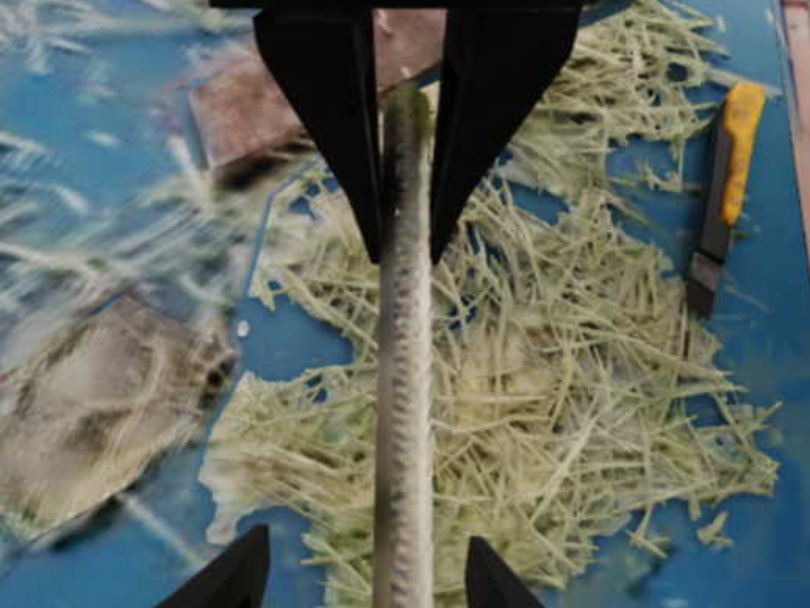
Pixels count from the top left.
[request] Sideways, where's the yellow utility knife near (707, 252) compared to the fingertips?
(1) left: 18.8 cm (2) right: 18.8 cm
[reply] (2)
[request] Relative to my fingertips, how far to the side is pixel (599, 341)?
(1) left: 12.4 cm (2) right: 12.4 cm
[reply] (2)
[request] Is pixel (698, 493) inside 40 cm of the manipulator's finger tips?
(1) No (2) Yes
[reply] (2)
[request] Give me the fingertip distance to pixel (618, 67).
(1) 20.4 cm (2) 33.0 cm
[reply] (2)
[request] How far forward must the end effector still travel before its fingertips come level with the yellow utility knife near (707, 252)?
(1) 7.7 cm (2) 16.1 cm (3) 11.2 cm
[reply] (2)
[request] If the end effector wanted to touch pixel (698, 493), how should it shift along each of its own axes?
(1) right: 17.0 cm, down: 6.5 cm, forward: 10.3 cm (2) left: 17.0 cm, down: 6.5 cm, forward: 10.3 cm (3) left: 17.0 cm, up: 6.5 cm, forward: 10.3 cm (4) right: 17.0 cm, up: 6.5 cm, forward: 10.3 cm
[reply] (1)
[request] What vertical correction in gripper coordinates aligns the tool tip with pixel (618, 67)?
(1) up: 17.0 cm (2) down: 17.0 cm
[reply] (1)
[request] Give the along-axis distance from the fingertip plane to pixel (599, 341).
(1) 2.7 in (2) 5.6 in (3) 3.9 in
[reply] (2)
